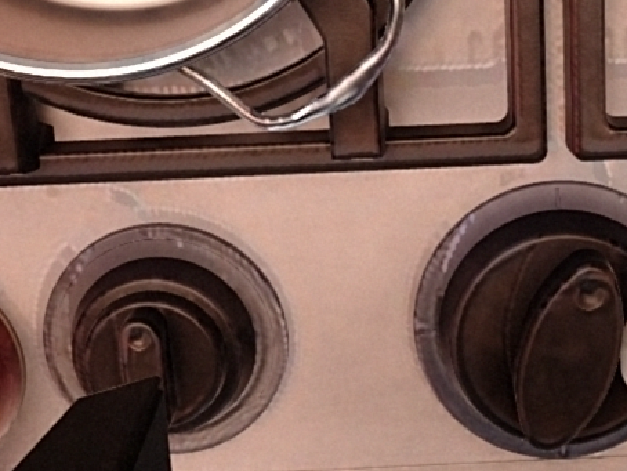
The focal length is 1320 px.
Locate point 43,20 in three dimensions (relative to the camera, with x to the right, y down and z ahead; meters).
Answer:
(-0.045, -0.036, 0.231)

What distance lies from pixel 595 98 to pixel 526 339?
4.6 centimetres

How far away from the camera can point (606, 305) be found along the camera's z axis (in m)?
0.239

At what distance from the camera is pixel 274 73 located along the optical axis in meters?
0.242

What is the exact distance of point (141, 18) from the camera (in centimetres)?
23.3

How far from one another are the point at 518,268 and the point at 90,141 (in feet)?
0.281

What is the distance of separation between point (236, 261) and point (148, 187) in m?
0.022

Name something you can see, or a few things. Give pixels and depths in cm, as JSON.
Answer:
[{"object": "knob", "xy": [547, 296], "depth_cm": 24.0}]

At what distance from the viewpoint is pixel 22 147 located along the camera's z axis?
0.806ft

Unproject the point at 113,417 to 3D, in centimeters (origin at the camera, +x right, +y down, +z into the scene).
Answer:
(-1.9, 1.7, 12.6)

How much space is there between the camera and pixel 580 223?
0.249 meters

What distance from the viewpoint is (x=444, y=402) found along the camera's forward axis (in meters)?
0.268

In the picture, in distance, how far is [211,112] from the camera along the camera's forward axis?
244 millimetres

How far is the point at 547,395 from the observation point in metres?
0.244
